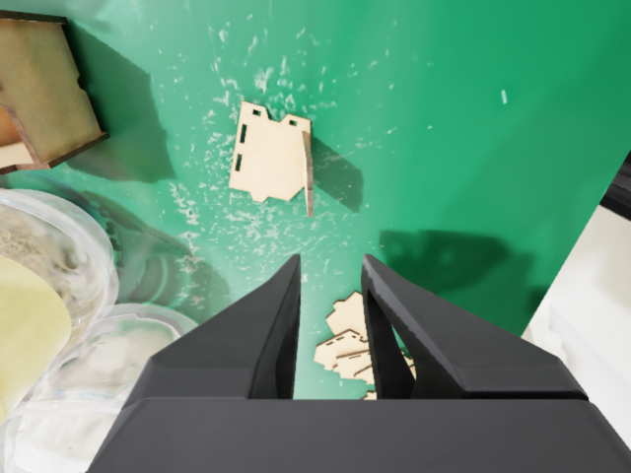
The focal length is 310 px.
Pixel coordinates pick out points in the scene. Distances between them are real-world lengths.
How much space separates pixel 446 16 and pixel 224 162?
151 millimetres

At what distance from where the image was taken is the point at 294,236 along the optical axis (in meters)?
0.234

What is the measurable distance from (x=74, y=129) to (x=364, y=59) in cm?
15.9

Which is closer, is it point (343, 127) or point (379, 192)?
point (343, 127)

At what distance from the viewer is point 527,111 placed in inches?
7.73

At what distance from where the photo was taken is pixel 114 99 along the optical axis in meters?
0.176

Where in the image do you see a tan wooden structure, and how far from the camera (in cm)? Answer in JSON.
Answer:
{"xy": [307, 153], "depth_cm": 15.2}

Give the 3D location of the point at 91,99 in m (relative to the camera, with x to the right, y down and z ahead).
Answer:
(-0.127, -0.078, 0.175)

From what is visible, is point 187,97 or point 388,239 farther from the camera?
point 388,239

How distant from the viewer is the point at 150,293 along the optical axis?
0.253 metres

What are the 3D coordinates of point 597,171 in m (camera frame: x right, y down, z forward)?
(0.204, -0.047, 0.223)

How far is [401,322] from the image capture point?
0.074 metres

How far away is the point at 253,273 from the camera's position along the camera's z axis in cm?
24.9

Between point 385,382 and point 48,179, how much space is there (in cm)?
23.2

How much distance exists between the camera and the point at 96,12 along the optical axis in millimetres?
155

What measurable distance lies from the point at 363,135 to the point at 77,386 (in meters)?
0.232

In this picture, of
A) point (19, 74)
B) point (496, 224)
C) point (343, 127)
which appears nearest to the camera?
point (19, 74)

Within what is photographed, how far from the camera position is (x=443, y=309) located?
6.9 centimetres
